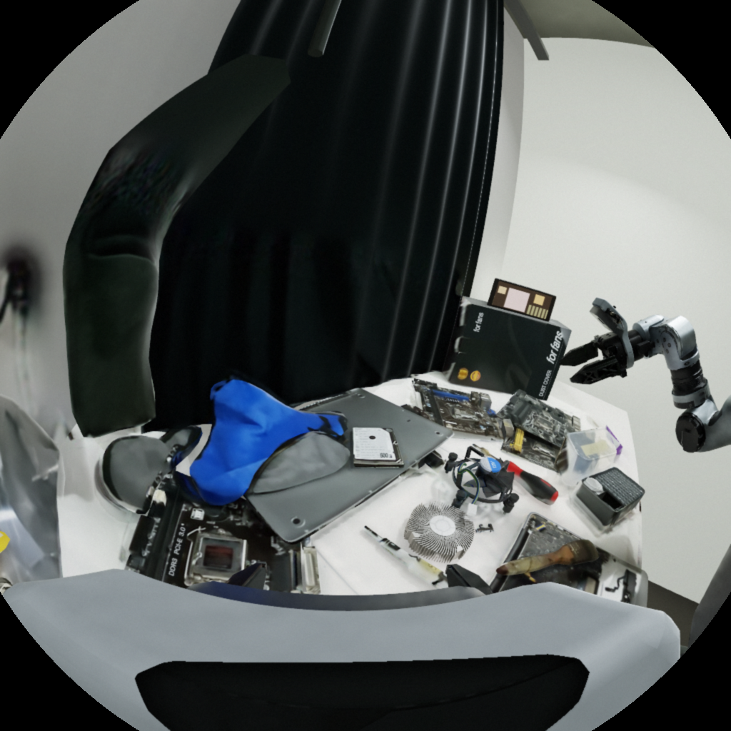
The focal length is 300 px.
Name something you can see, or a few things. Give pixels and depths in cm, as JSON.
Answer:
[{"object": "clear plastic container", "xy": [593, 442], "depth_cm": 45.2}, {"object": "silver laptop hard drive", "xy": [376, 445], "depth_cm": 41.7}, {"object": "dark gray rounded pouch", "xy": [140, 471], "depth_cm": 26.9}, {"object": "large black box", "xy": [488, 335], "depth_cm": 74.8}, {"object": "silver round finned heatsink", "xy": [441, 530], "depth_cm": 30.7}, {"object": "black motherboard", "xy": [468, 410], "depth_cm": 63.1}]

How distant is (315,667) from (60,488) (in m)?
0.346

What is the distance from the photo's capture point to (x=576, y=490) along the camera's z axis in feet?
1.254

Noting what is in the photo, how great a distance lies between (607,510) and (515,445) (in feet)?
0.765

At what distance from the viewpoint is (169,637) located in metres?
0.009

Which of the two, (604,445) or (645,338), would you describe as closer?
(645,338)

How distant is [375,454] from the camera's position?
0.395 m

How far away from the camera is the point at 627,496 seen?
0.336 meters

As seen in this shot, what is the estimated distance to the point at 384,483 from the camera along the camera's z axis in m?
0.350

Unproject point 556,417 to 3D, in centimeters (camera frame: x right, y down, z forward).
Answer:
(51.1, 14.1, 67.2)

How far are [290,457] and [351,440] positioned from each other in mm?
102

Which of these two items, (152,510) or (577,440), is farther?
(577,440)

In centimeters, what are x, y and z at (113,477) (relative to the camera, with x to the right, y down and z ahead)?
(-29.2, 13.0, 23.9)

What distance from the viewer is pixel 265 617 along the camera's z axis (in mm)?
14

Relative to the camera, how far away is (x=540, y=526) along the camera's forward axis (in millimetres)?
320

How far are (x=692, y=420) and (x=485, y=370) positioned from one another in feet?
1.877

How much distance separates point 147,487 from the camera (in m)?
0.263

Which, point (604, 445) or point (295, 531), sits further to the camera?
point (604, 445)
